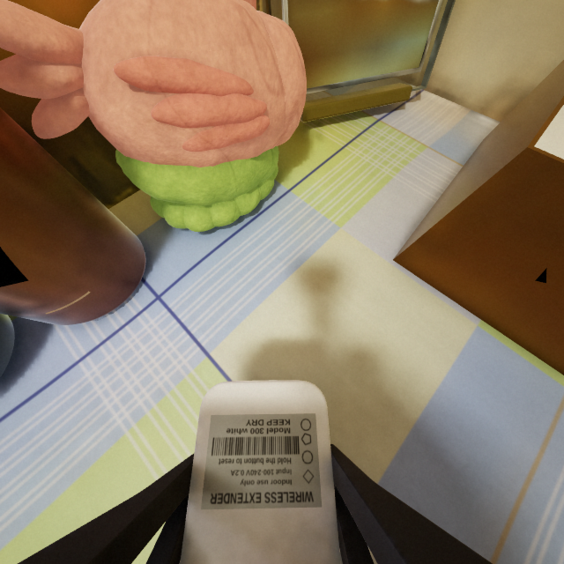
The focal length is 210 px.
Query: Is the point at (x=563, y=98) less than 49 millimeters out from the lens? True or false?
Result: false
Query: Between the point at (x=209, y=452) and the point at (x=100, y=114), which is nearer the lens?
Result: The point at (x=209, y=452) is closest.
Query: what depth is the point at (x=222, y=466) at
Report lengths in millimeters.
Result: Roughly 84 millimeters.
